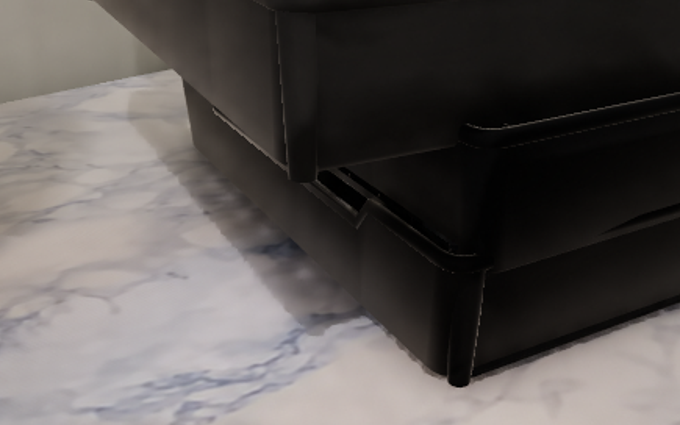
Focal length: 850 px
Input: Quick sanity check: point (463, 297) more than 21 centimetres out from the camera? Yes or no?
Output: Yes
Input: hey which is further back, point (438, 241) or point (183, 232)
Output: point (183, 232)
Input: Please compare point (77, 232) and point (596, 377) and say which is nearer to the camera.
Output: point (596, 377)
